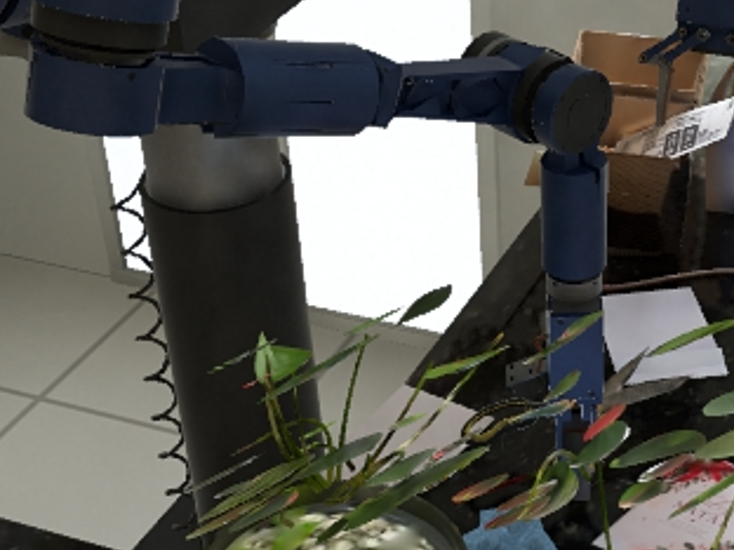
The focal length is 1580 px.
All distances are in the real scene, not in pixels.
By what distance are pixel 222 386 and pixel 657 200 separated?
0.50 metres

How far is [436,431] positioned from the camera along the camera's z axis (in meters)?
1.40

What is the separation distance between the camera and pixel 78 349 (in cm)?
316.5

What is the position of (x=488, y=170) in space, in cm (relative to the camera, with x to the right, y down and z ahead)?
(21.4, -18.4, 278.4)

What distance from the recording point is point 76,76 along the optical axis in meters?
0.86

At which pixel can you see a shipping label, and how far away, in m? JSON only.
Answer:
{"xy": [671, 139], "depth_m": 1.617}

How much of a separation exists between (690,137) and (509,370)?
1.574ft

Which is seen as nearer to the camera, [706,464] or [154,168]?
[706,464]

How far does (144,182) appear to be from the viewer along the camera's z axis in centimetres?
165.2

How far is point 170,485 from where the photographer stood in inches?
109.36

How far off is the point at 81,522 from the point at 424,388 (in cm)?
139.7

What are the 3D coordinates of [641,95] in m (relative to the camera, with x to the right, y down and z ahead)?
(0.295, -0.194, 1.694)

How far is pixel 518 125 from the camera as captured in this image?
110.9 centimetres

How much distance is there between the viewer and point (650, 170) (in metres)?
1.59

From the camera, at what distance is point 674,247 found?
64.29 inches

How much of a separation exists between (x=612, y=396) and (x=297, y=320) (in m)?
0.45
